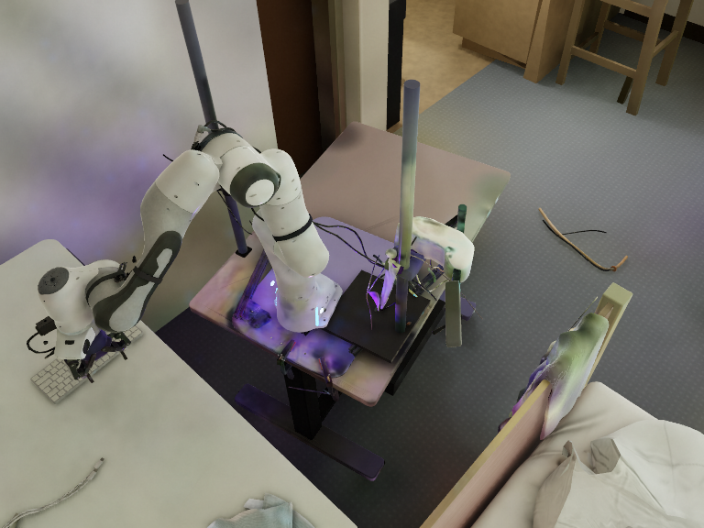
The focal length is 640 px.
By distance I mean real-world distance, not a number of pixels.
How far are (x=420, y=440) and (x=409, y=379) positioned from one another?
0.908 feet

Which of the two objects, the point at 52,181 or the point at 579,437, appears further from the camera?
the point at 52,181

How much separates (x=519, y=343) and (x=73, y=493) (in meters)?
1.915

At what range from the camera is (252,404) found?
2503 mm

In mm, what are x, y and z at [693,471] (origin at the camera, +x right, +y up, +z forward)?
(906, -551, 1686)

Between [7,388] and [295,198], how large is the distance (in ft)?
2.934

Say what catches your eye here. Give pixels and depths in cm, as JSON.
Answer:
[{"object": "towel", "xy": [565, 379], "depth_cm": 156.1}]

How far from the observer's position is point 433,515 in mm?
1339

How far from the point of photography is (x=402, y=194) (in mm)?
1455

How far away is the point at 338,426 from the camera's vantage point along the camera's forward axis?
2.539 metres

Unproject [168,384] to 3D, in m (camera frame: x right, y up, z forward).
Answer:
(-0.470, -0.309, 1.626)

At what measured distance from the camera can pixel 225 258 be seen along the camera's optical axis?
295.8 cm

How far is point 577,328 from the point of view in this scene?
169.0 centimetres

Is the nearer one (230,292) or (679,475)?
(679,475)

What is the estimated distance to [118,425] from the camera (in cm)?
155.4

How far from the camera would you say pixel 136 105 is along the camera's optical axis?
2167mm

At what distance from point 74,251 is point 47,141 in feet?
1.488

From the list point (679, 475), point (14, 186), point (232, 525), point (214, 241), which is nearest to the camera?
point (232, 525)
